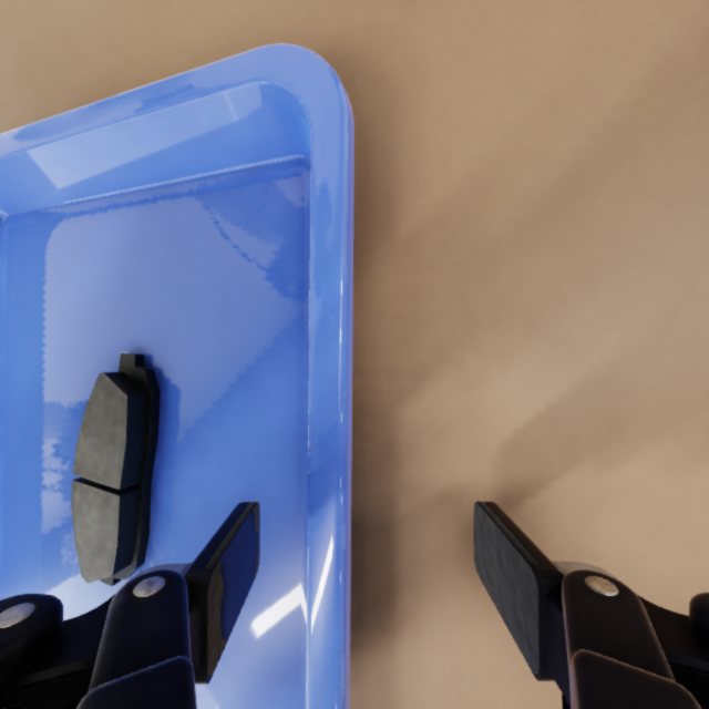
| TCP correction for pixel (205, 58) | left 0.08 meters / up 0.20 meters |
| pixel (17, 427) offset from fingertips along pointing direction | 0.09 meters |
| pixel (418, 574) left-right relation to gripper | right |
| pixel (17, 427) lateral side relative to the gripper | left |
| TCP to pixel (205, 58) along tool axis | 0.05 meters |
